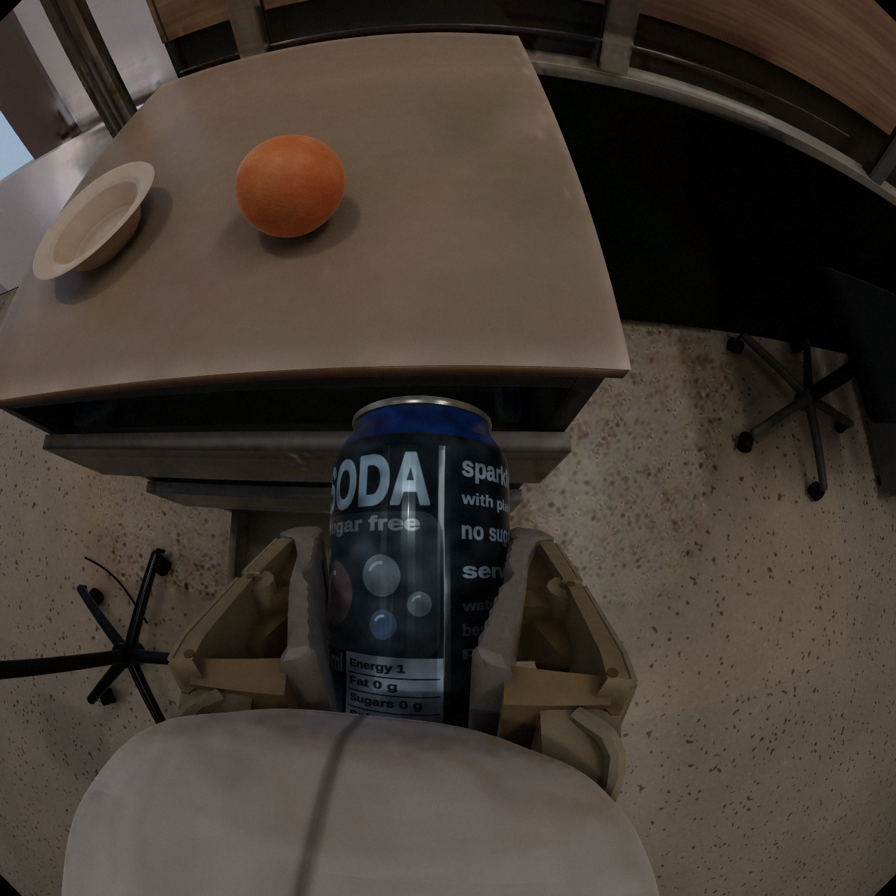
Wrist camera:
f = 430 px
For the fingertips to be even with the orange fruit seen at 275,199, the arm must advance 12 cm.
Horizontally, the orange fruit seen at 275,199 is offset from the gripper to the left.
